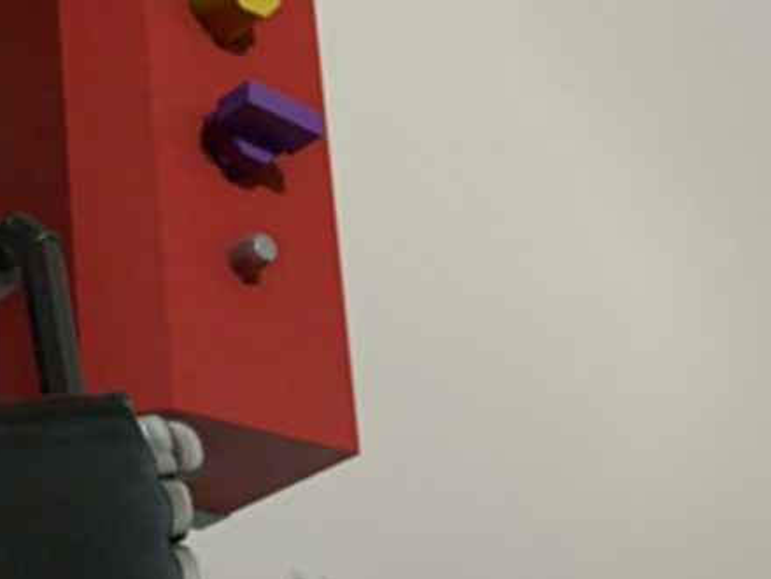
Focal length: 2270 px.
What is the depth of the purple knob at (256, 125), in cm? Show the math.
True span ≈ 3.5 cm
Edges: (210, 154), (295, 101)
Apparent span = sqrt((295 - 210)^2 + (154 - 101)^2) = 100 px
Distance from the camera = focal length * true span / apparent span = 2270 * 3.5 / 100 = 79.5 cm
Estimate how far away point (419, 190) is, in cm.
119.8
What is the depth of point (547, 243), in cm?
126.2
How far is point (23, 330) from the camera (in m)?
0.78
